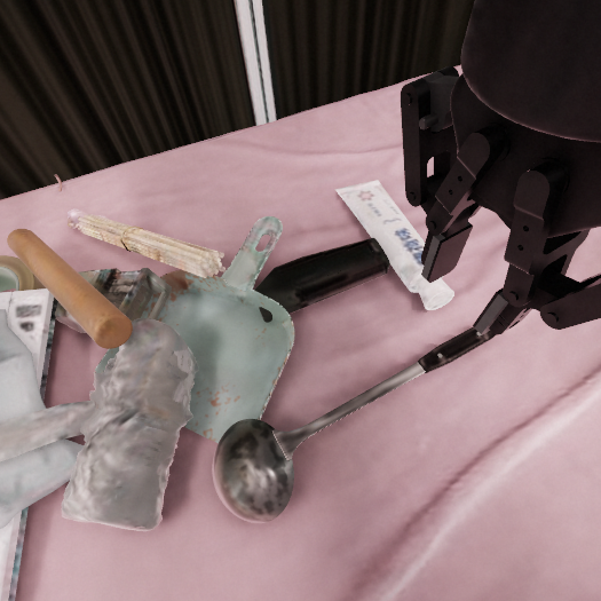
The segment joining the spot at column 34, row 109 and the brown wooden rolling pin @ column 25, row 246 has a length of 17.1 in.
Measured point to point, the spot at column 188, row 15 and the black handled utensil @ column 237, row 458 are 32.8 in apart.
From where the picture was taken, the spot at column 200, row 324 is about 14.0 in away.
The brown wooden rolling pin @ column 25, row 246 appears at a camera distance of 13.9 in.
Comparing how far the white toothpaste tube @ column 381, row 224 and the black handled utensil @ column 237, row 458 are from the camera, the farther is the white toothpaste tube.
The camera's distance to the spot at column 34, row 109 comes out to 25.2 in.
